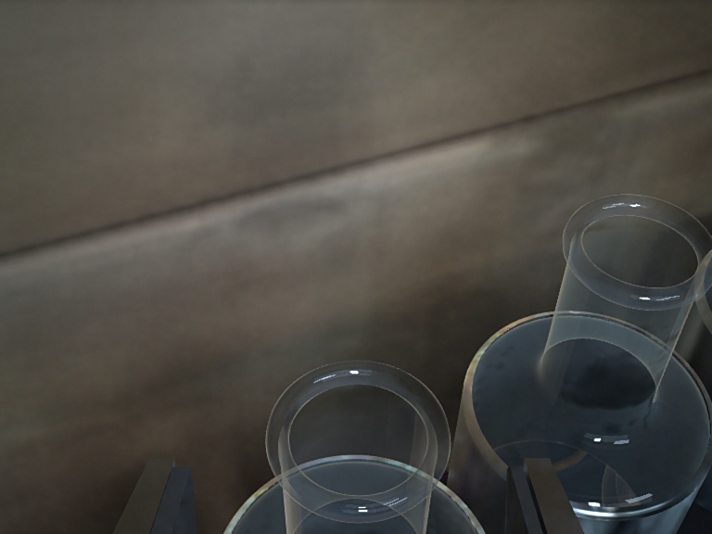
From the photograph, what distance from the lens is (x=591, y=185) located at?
0.23 metres

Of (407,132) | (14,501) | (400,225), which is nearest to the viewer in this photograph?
(407,132)

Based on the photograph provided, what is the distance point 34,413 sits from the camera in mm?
216

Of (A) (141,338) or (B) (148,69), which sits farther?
(A) (141,338)

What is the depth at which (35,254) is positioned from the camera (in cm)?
18.4

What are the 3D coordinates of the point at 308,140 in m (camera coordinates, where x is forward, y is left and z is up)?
(0.187, 0.010, 0.026)

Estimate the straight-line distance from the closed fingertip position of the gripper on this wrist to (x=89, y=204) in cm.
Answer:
7.8

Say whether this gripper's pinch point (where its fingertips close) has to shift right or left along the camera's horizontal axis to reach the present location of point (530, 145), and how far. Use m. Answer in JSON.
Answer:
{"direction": "right", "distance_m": 0.042}

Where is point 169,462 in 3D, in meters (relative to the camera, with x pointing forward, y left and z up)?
(0.148, 0.030, -0.031)

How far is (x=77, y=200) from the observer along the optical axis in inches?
6.98

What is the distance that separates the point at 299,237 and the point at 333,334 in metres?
0.04

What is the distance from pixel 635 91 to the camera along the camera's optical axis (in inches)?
8.38

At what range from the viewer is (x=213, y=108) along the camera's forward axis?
17.3 cm

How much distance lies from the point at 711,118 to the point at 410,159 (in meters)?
0.08

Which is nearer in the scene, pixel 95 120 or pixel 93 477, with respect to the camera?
pixel 95 120

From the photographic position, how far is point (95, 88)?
0.528 feet

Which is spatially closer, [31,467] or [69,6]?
[69,6]

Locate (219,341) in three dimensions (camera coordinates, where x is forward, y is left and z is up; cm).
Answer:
(22.2, 3.3, -1.8)

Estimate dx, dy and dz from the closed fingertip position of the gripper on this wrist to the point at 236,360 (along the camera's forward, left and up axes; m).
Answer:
(0.079, 0.029, 0.015)

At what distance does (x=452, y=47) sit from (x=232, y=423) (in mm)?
120

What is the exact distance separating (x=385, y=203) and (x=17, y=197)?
0.08 meters

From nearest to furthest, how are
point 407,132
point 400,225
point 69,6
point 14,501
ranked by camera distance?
point 69,6 → point 407,132 → point 400,225 → point 14,501

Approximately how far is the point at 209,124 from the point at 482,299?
4.04 inches

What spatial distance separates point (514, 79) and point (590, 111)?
0.088 feet

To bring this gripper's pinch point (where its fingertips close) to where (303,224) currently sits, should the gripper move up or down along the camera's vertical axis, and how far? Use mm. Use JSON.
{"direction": "up", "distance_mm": 48}

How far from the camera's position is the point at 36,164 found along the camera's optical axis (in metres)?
0.17

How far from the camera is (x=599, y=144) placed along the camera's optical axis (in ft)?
0.72
